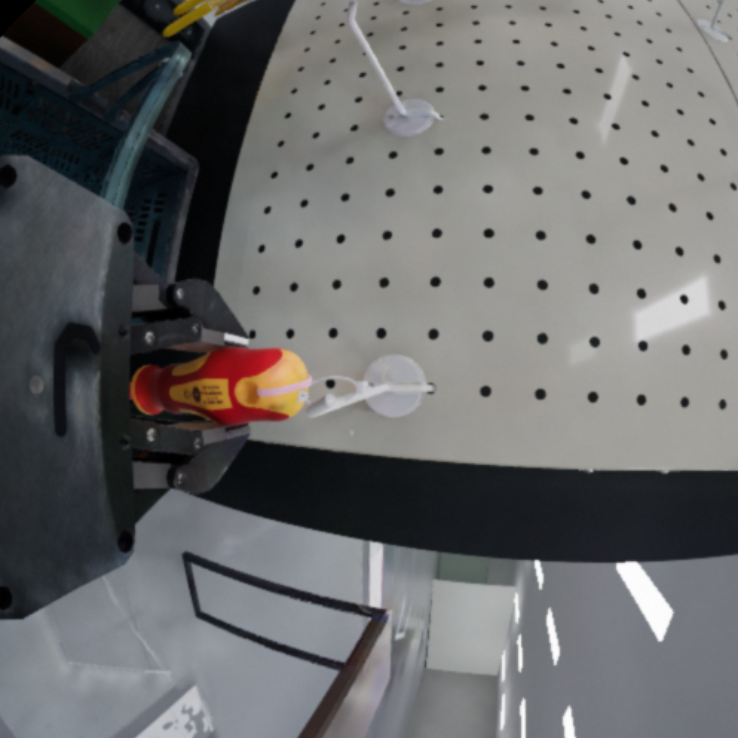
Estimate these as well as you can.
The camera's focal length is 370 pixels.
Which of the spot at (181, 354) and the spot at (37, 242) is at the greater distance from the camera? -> The spot at (181, 354).
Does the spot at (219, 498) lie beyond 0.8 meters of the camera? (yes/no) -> No.
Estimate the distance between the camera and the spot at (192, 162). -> Roughly 0.329 meters.
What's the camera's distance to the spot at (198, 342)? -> Roughly 0.127 meters.
